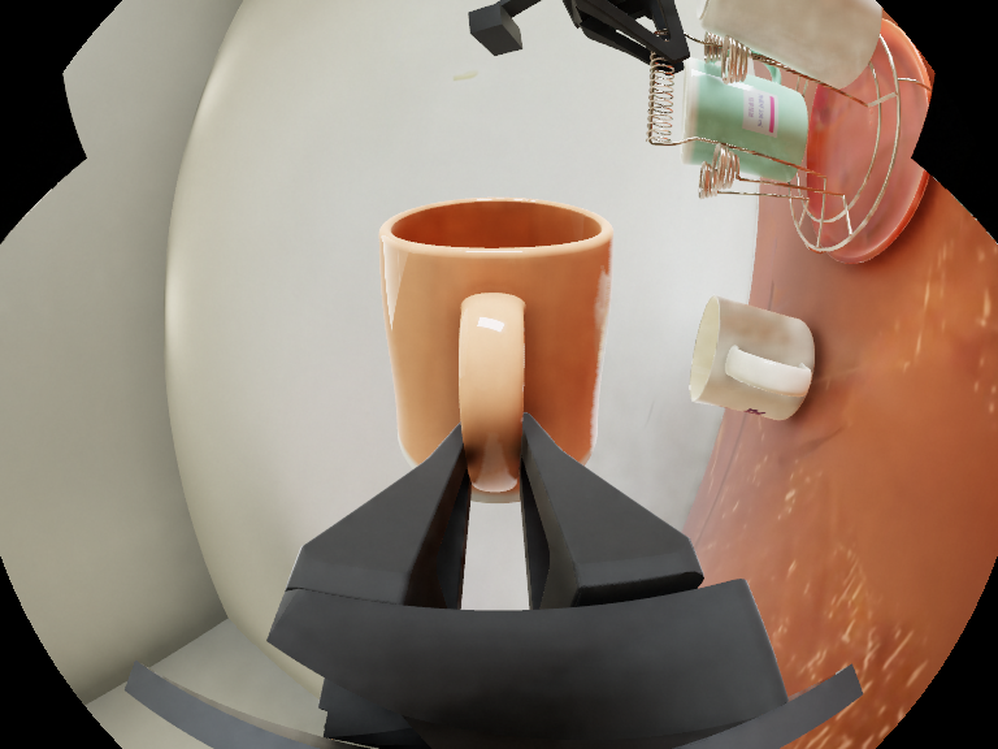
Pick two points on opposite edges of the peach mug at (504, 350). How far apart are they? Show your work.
Real span ≈ 7.6 cm
Endpoints: (388, 350), (605, 350)
Apparent span = 605 - 388 = 217 px
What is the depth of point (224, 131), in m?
0.788
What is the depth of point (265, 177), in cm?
71.0
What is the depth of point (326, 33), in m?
0.586
